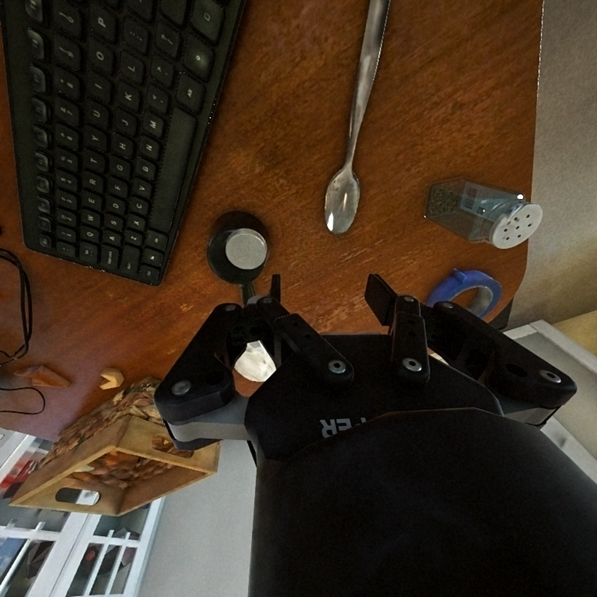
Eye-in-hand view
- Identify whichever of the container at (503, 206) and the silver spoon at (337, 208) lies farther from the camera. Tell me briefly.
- The silver spoon.
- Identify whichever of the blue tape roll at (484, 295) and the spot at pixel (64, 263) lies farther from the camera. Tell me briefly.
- The blue tape roll at (484, 295).
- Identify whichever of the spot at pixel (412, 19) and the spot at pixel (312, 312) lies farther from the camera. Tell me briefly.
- The spot at pixel (312, 312).
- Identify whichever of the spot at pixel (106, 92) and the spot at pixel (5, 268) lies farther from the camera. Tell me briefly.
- The spot at pixel (5, 268).
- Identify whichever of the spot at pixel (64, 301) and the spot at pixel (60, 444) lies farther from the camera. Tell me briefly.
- The spot at pixel (60, 444).
